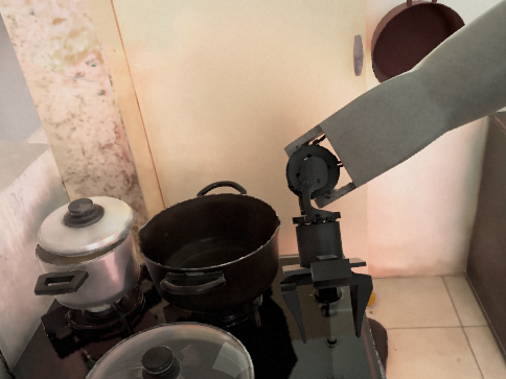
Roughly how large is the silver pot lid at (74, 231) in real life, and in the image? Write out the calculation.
True span ≈ 16.5 cm
Edges: (42, 248), (129, 204)
Span in the image = √((129 - 42)² + (248 - 204)²) = 97 px
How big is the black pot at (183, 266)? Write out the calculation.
True span ≈ 23.2 cm
Edges: (152, 281), (279, 218)
Span in the image = √((279 - 152)² + (281 - 218)²) = 142 px
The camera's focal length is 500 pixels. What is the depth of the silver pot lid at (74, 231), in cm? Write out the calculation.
Distance from the camera = focal length × true span / span in the image = 500 × 16.5 / 97 = 85.1 cm
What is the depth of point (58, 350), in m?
0.863
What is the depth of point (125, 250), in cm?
83.9
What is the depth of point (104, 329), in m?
0.881
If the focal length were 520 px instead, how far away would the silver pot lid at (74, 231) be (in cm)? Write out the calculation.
Distance from the camera = focal length × true span / span in the image = 520 × 16.5 / 97 = 88.5 cm
